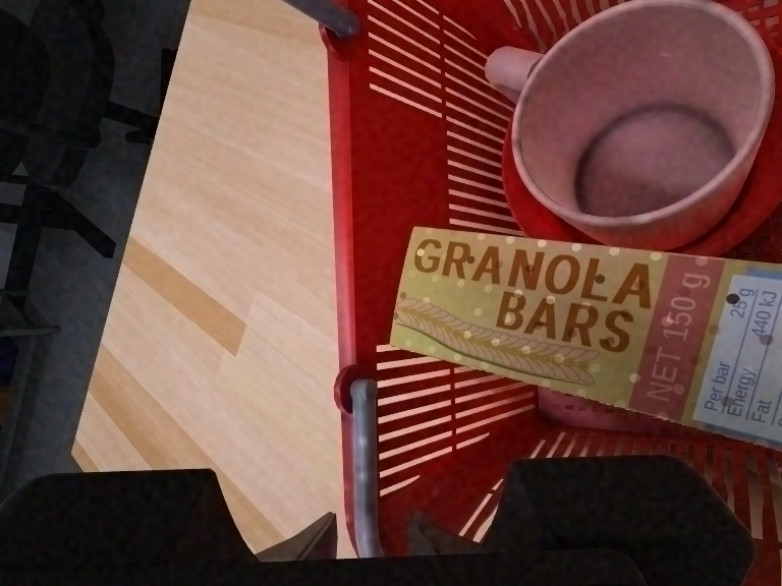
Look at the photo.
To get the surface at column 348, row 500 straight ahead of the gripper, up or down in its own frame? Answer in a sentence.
In the end effector's frame, pointing straight at the surface at column 348, row 500 requires the gripper to move down.

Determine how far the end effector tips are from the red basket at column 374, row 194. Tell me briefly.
About 11.9 cm from the red basket.

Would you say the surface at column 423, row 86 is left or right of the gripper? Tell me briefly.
Going by the photo, right.

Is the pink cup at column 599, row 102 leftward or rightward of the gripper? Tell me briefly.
Should be right.

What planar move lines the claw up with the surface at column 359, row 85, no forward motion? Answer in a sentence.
0.2 cm to the left and 12.6 cm up should do it.

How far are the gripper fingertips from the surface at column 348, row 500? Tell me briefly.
My estimate: 2.9 cm.

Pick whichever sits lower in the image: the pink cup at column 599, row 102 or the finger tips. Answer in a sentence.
In the image, the finger tips appear lower than the pink cup at column 599, row 102.

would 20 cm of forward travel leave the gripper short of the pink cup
Nope.

